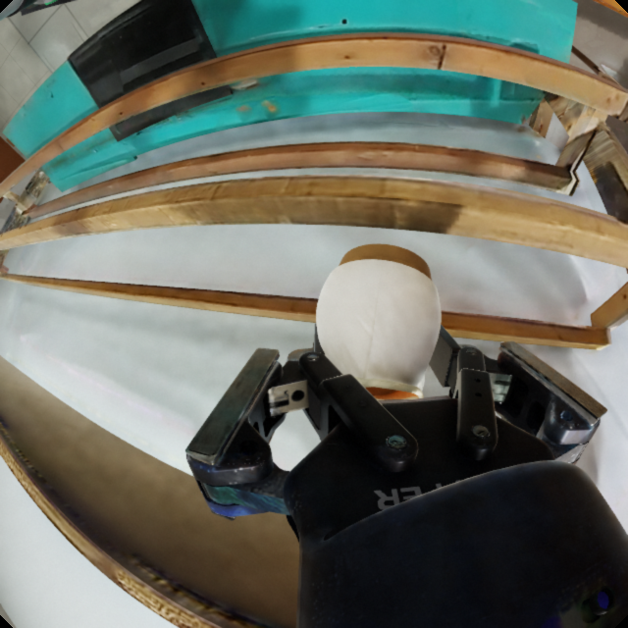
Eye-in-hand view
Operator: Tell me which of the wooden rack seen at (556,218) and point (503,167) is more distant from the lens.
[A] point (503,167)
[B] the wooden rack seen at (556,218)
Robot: A
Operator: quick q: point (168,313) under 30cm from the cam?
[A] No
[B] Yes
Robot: A
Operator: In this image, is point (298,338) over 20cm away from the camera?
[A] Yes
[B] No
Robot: A
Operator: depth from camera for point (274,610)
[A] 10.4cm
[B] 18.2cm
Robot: A
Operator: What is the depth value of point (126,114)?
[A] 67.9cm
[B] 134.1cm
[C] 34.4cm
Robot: C
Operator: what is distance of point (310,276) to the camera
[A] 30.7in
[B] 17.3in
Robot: B
